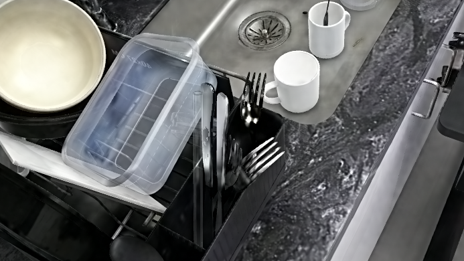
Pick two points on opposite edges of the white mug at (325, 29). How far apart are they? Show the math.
Actual span ≈ 6.9 cm
Opposite edges: (308, 29), (345, 29)
Span in pixels = 345 - 308 = 37 px
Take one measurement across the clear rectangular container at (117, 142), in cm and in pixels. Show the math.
Actual span ≈ 18.1 cm
Opposite edges: (102, 184), (183, 37)
Span in pixels = √((183 - 102)² + (184 - 37)²) = 168 px
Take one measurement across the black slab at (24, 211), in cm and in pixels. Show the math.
Actual span ≈ 4.6 cm
Opposite edges: (12, 231), (40, 186)
Span in pixels = √((40 - 12)² + (231 - 186)²) = 53 px
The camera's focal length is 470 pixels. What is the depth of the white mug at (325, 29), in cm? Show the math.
Distance = focal length · actual span / span in pixels = 470 · 6.9 / 37 = 87.6 cm
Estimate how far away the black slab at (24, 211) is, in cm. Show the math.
Distance = focal length · actual span / span in pixels = 470 · 4.6 / 53 = 40.8 cm
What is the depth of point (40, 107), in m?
0.604
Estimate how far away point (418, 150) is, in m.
1.447
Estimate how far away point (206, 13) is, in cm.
101.3
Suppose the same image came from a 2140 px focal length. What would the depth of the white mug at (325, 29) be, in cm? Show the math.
Distance = focal length · actual span / span in pixels = 2140 · 6.9 / 37 = 399.1 cm
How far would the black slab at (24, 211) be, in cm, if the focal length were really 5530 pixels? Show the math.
Distance = focal length · actual span / span in pixels = 5530 · 4.6 / 53 = 480.0 cm
